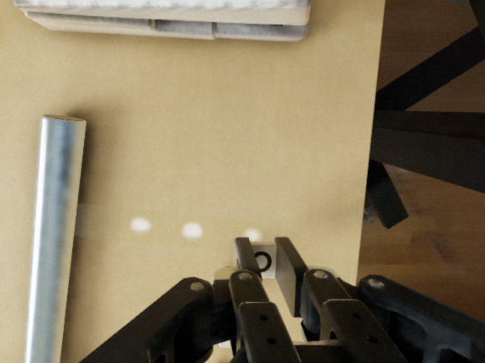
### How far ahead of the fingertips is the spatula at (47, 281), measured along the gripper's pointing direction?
1.0 centimetres

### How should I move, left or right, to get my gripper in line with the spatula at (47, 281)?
left

